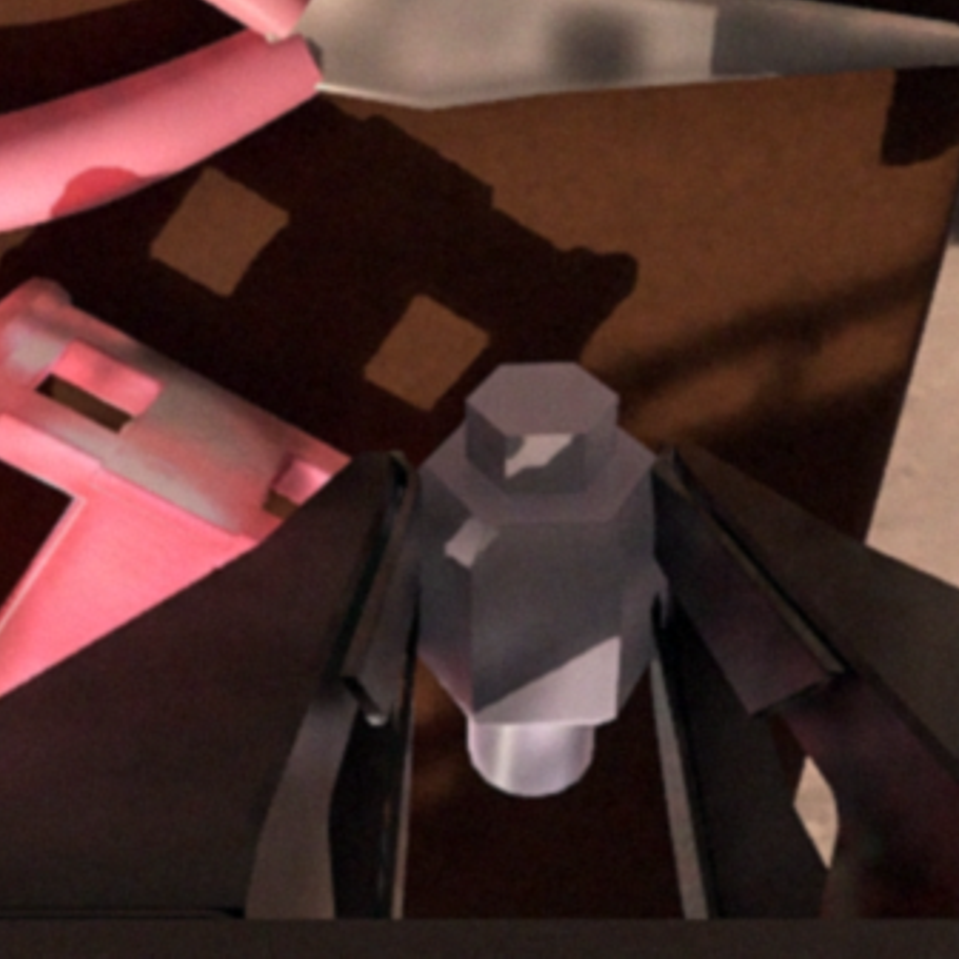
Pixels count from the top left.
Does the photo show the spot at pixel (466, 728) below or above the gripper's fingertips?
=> Below
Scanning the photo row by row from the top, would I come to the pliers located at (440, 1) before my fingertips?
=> Yes
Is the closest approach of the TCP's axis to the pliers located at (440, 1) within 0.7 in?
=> No
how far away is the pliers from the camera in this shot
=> 5.5 in
